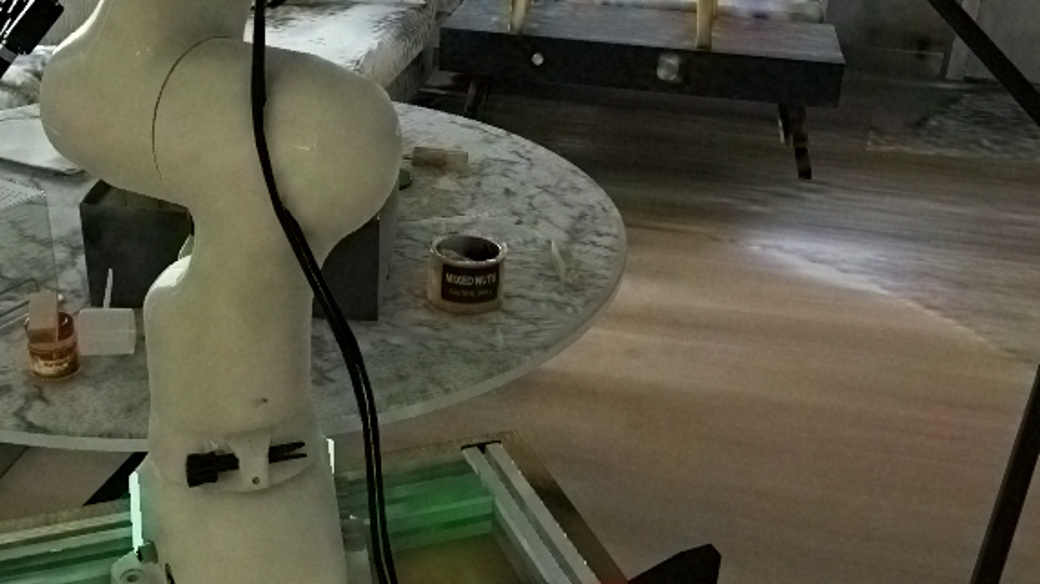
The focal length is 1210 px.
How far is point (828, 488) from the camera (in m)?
2.336
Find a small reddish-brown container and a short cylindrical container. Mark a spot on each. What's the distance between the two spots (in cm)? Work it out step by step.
Small reddish-brown container: at (49, 360), depth ~ 113.0 cm
Short cylindrical container: at (467, 291), depth ~ 128.6 cm
Difference across the image ~ 39.5 cm
Depth difference = 128.6 - 113.0 = 15.6 cm
Distance = sqrt(difference across the image**2 + depth difference**2) = sqrt(39.5**2 + 15.6**2) = 42.5 cm
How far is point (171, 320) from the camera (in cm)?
76.9
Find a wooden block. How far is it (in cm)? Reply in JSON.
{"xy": [48, 305], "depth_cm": 113.0}
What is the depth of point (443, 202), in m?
1.587
